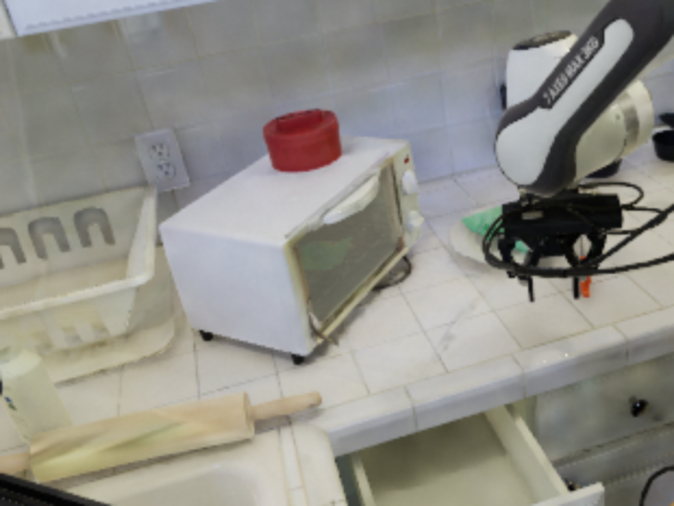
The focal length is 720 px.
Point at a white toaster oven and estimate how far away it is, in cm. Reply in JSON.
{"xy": [305, 261], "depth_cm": 98.2}
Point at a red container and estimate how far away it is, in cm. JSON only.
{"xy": [311, 146], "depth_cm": 110.8}
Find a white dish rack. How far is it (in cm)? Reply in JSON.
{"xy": [11, 311], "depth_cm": 100.9}
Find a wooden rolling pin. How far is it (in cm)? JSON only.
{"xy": [222, 413], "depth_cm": 89.0}
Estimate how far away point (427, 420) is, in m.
0.96
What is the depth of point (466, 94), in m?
1.44
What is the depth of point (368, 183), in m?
1.06
